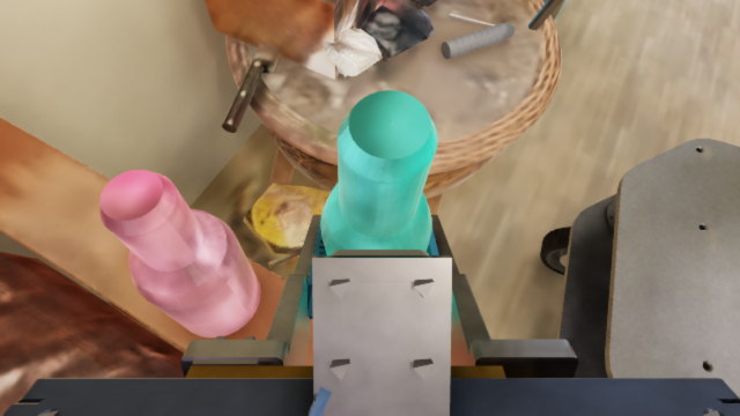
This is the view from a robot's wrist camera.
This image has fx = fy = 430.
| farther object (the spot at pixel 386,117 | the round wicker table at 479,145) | The round wicker table at 479,145. |
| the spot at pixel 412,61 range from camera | 63.0 centimeters. |
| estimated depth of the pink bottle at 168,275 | 19.5 centimeters. |
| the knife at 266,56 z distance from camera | 59.4 centimeters. |
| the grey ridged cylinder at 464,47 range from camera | 62.4 centimeters. |
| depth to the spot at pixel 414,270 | 8.3 centimeters. |
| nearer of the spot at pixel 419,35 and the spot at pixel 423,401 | The spot at pixel 423,401. |
